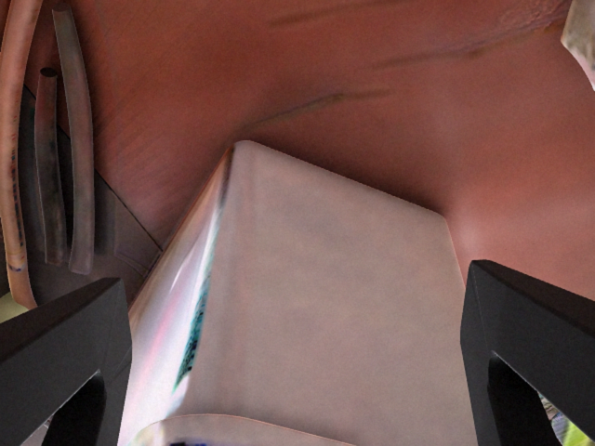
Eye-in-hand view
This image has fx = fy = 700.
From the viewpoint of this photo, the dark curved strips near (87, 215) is thirty-one centimetres away.
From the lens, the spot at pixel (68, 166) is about thirty centimetres away.
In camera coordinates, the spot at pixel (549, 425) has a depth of nine centimetres.
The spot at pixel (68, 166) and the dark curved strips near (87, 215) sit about two centimetres from each other.
